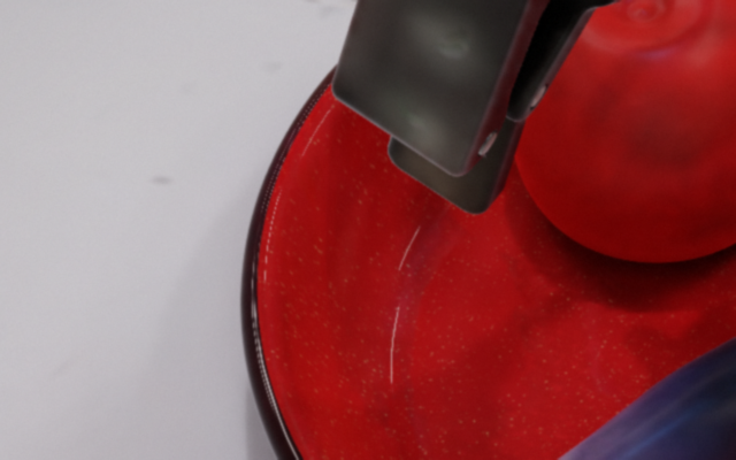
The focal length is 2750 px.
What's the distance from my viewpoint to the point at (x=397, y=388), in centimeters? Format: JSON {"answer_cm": 64.5}
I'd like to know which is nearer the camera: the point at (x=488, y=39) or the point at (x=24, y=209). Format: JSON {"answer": "point at (x=488, y=39)"}
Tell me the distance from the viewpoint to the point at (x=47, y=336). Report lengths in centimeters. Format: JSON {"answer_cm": 66.9}
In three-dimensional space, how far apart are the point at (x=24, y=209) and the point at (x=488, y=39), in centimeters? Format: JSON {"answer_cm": 28.4}
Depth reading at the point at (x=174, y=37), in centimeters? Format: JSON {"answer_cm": 73.4}
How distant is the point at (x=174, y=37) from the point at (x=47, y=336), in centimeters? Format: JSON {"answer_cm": 10.4}
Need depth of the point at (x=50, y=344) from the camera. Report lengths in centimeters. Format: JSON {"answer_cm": 66.7}
